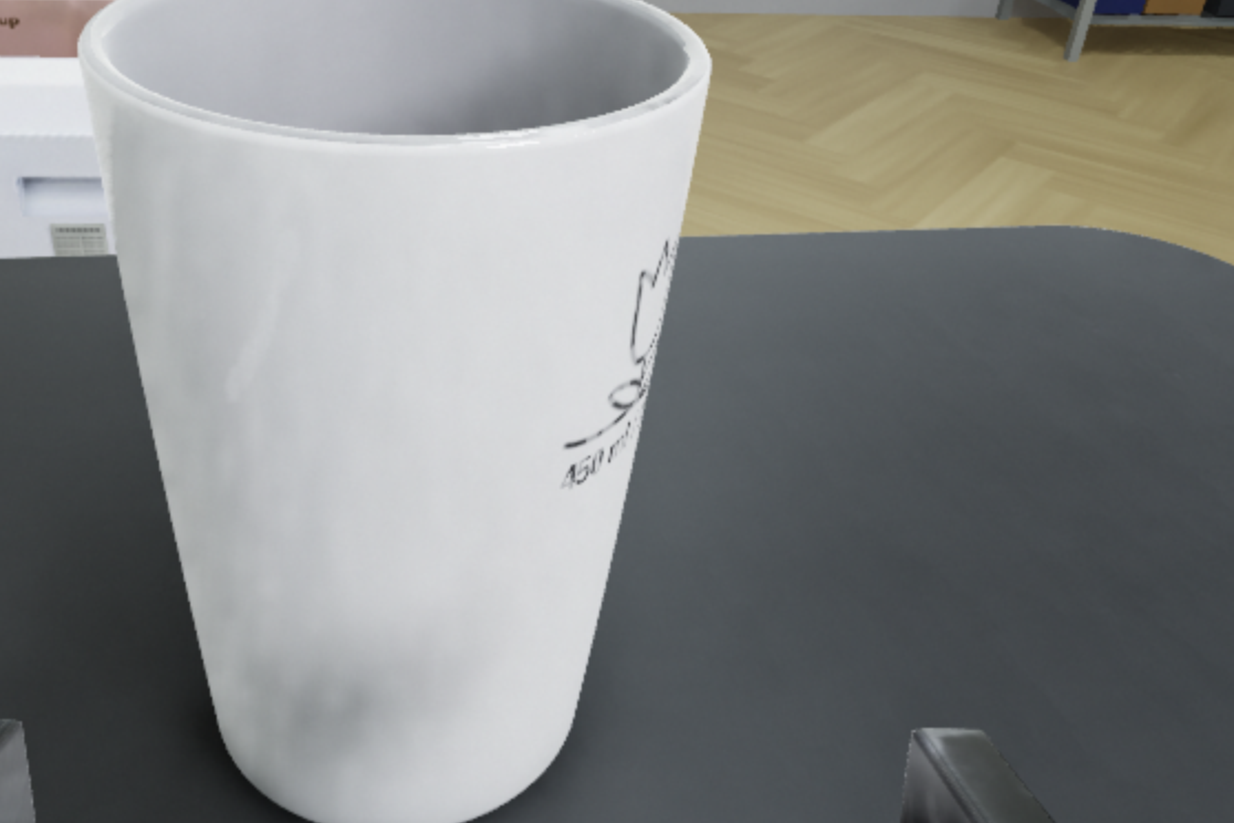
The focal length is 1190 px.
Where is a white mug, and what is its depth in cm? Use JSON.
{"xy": [365, 618], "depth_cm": 17.0}
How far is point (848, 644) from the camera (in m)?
0.25
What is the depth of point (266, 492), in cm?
16.0
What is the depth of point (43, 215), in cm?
118.1
